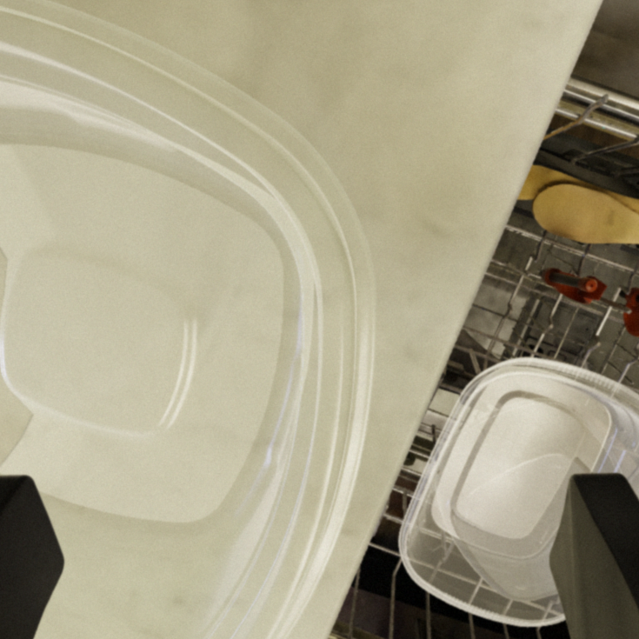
The dishwasher rack near (462, 360) is at a depth of 586 millimeters.
The distance from the camera to the clear container near (481, 539) is 487 millimeters.
As for the clear lunch box near (534, 434) and point (587, 28), the farther away is the clear lunch box near (534, 434).
Comparing how far point (371, 575) and the wooden utensil near (562, 216) are from the camera, the nearer is the wooden utensil near (562, 216).
From the camera's viewpoint, the farther of point (520, 171) and point (383, 544) is point (383, 544).
